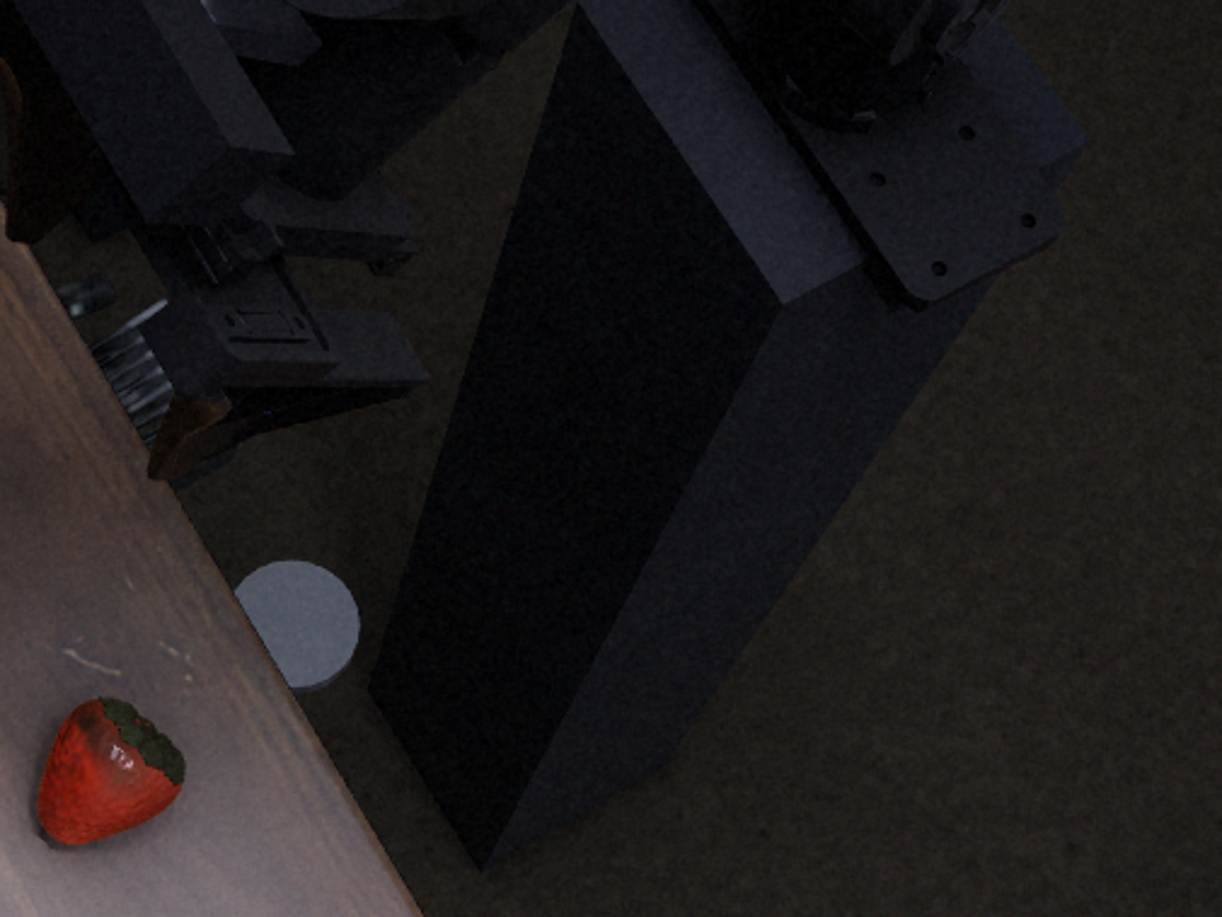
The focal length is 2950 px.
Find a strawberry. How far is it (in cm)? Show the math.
Position in the image: (105, 775)
Endpoints: (46, 831), (154, 723)
Apparent span = √((154 − 46)² + (831 − 723)²) = 153 px
Physical span ≈ 5.0 cm
Distance from the camera = focal length × physical span / apparent span = 2950 × 5.0 / 153 = 96.4 cm
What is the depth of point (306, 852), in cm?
97.0
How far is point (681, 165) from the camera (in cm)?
108.0
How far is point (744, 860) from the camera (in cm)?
189.5
